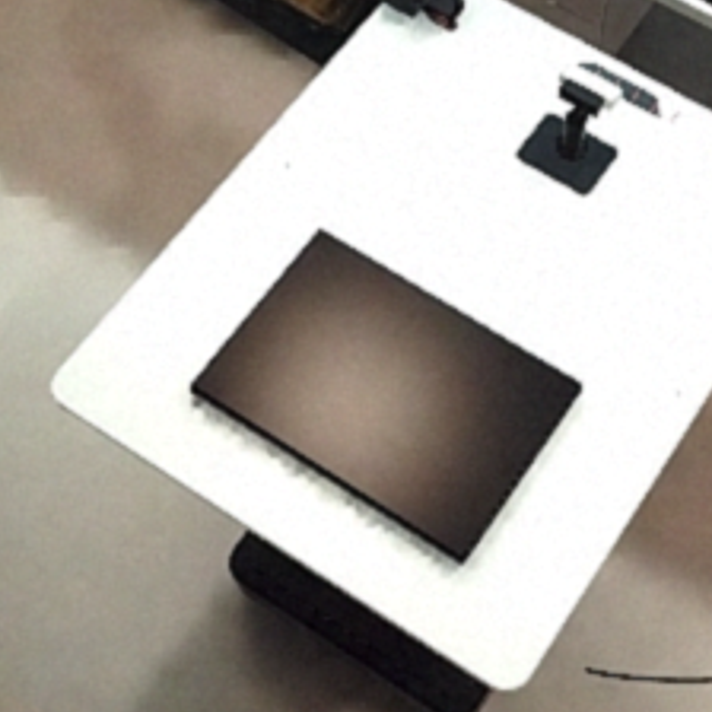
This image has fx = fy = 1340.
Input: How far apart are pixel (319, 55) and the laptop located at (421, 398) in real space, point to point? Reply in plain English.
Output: In the real scene, pixel (319, 55) and the laptop located at (421, 398) are separated by 1.31 m, point to point.
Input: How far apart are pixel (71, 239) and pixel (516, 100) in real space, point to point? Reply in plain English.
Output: In the real scene, pixel (71, 239) and pixel (516, 100) are separated by 1.12 m, point to point.
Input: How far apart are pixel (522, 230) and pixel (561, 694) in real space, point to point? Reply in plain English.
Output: In the real scene, pixel (522, 230) and pixel (561, 694) are separated by 0.88 m, point to point.
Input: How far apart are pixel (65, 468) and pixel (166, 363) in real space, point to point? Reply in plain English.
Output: In the real scene, pixel (65, 468) and pixel (166, 363) are separated by 0.85 m, point to point.
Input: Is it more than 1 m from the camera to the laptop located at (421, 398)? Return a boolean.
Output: True
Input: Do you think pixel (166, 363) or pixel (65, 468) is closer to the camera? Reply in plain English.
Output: Of pixel (166, 363) and pixel (65, 468), nearest the camera position is pixel (166, 363).
